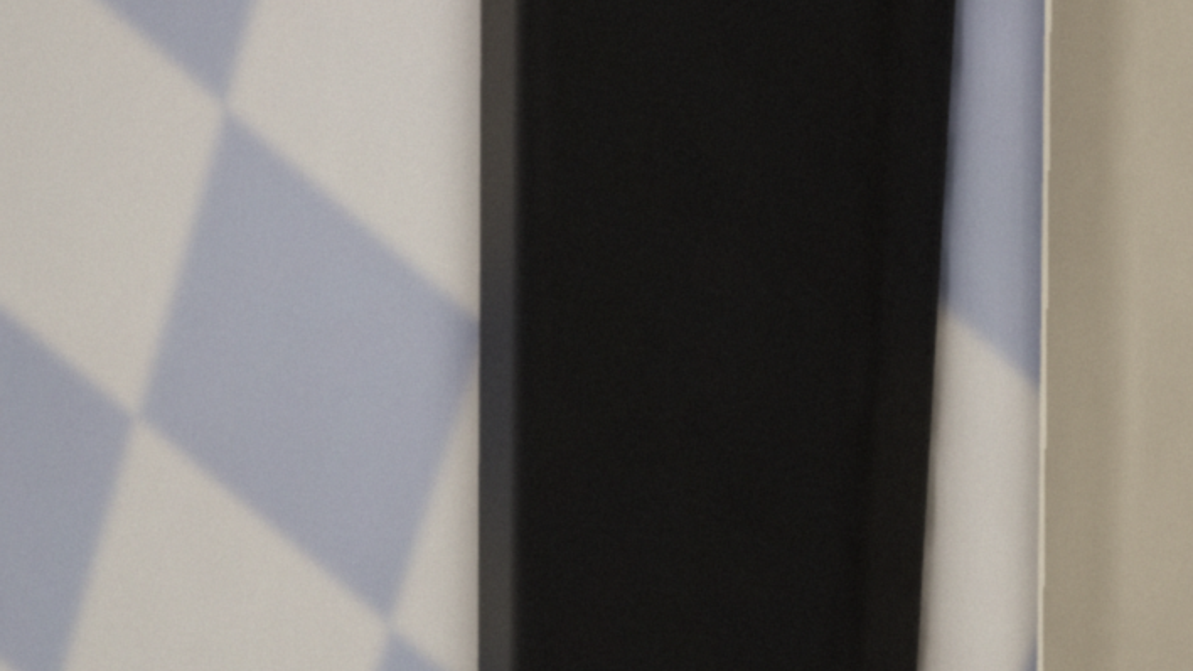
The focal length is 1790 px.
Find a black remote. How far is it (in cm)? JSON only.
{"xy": [742, 354], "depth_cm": 16.6}
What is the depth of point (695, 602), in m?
0.171
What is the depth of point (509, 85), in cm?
16.5
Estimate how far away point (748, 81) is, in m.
0.161
